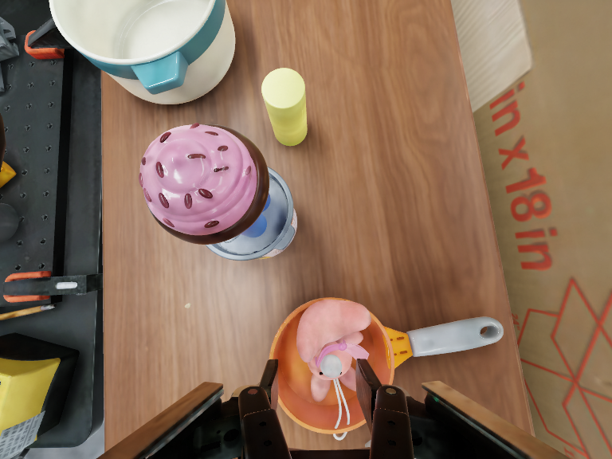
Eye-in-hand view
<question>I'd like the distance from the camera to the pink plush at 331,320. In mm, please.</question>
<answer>166 millimetres</answer>
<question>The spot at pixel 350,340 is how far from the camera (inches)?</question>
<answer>7.1 inches</answer>
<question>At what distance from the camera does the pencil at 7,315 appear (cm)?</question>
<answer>26.0 centimetres</answer>
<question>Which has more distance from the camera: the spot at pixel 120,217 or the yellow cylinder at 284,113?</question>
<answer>the spot at pixel 120,217</answer>
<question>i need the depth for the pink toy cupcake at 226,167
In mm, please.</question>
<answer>87 millimetres</answer>
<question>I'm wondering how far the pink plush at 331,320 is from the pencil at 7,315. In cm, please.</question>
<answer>33.9 centimetres</answer>
